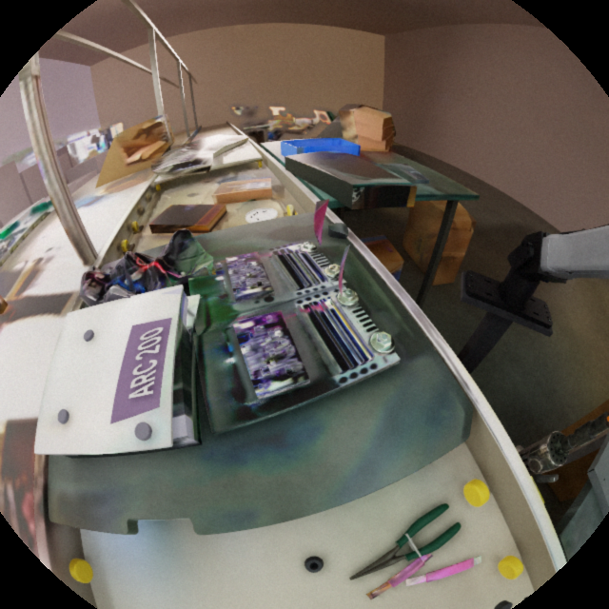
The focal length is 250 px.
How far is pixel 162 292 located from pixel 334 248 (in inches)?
12.71

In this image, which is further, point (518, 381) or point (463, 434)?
point (518, 381)

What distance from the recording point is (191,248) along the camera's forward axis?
0.41m

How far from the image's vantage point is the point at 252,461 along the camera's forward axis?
226 millimetres

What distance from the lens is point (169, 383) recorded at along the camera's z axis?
23.2 centimetres

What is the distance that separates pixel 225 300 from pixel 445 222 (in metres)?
0.97

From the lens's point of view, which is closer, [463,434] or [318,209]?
[463,434]

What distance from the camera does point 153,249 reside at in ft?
1.72

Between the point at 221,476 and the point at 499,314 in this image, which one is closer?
the point at 221,476

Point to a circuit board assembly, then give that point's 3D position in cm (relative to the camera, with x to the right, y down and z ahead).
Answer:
(248,376), at (-6.5, 8.4, 28.4)

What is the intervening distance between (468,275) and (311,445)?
39.2 cm

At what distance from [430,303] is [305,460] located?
4.667 ft

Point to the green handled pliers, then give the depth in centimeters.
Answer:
[414,528], 19.4 centimeters

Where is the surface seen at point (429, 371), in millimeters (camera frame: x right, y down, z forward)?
(161, 87, 293)

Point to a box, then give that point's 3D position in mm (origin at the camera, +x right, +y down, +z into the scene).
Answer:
(204, 214), at (-315, -282, 721)

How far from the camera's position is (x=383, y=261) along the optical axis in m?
1.21

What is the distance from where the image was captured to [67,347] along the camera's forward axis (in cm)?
25.8

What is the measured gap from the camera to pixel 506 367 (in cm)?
105.4

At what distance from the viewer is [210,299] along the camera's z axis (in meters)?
0.36

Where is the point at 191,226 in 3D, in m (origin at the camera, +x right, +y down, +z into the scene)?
(-0.335, -0.230, 0.680)

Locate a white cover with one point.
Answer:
(103, 383)
